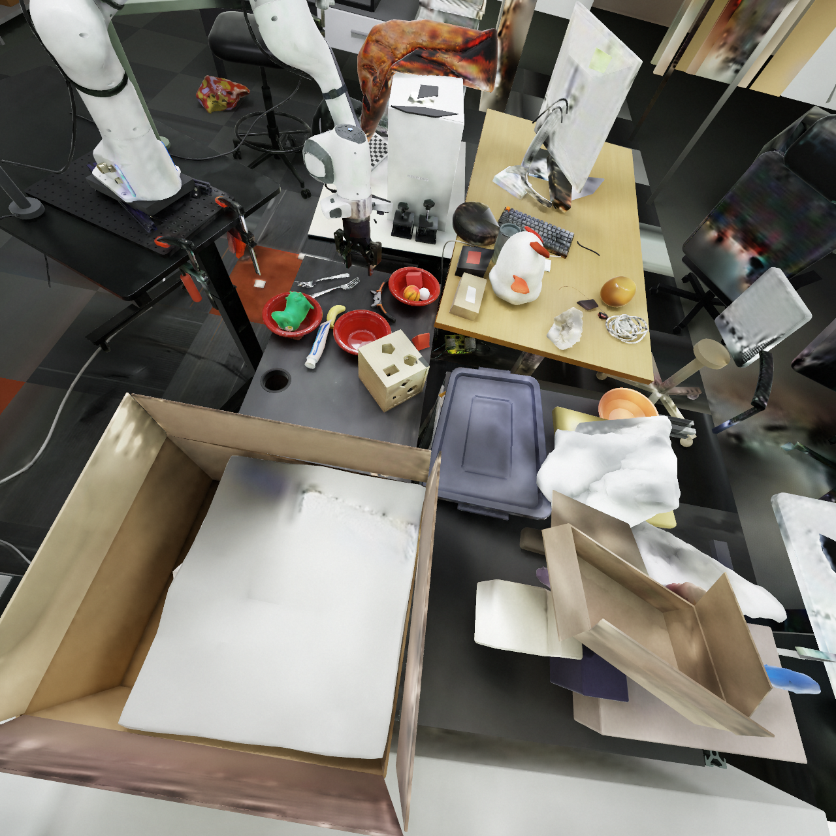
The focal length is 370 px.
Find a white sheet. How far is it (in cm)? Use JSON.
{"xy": [317, 592], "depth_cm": 60.4}
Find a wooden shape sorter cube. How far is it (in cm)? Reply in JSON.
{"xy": [375, 362], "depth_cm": 97.7}
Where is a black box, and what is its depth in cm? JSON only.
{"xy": [476, 267], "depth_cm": 129.8}
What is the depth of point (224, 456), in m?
0.74
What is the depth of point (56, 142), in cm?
111.7
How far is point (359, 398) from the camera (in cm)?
108.2
